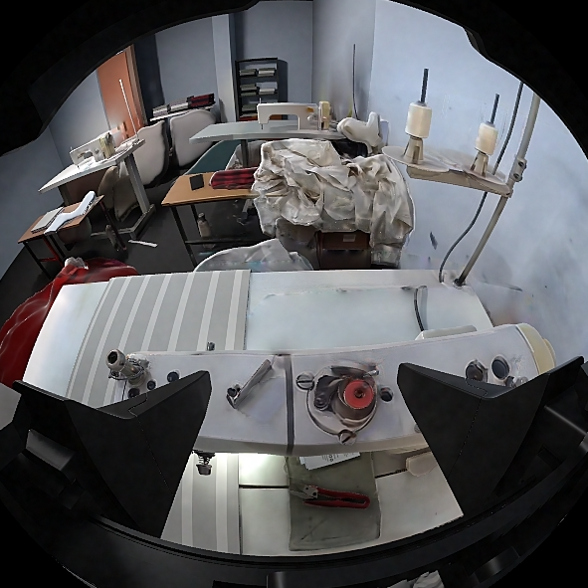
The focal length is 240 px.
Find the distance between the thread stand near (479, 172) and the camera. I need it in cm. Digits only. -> 28.5
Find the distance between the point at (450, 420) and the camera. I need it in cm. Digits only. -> 6.4
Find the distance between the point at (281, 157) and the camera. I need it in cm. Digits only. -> 97.7
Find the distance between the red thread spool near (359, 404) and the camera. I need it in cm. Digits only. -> 14.7
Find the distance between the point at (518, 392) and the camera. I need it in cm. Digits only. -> 3.9
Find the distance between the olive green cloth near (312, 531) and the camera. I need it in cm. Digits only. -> 22.7
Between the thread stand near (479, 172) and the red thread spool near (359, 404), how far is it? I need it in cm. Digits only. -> 40.0
